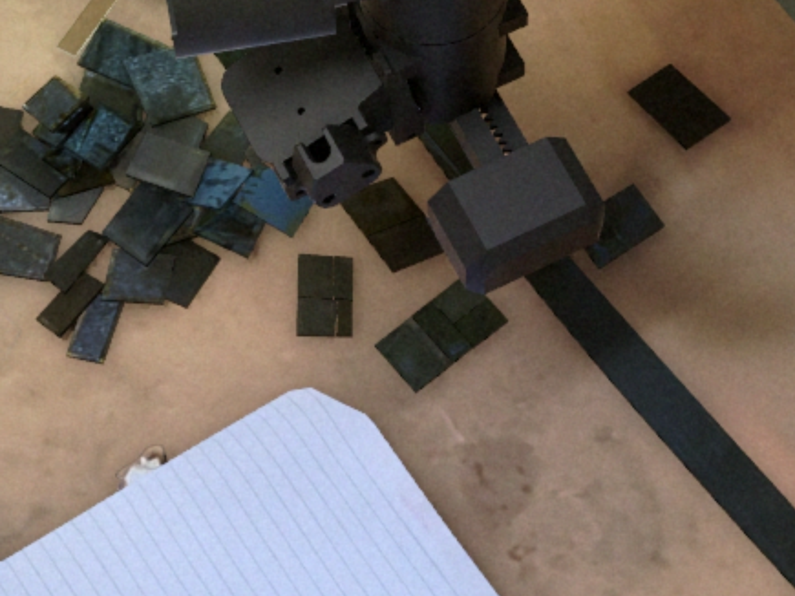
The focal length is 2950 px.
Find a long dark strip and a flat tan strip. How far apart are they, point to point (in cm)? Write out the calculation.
Long dark strip: pixel (788, 558), depth ≈ 124.7 cm
Flat tan strip: pixel (92, 11), depth ≈ 136.0 cm
Difference in the image plane ≈ 39.0 cm
Depth difference = 136.0 - 124.7 = 11.3 cm
Distance = √(difference in the image plane² + depth difference²) = √(39.0² + 11.3²) = 40.6 cm
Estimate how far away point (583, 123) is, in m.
1.34
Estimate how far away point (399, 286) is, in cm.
130.3
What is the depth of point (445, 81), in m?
1.14
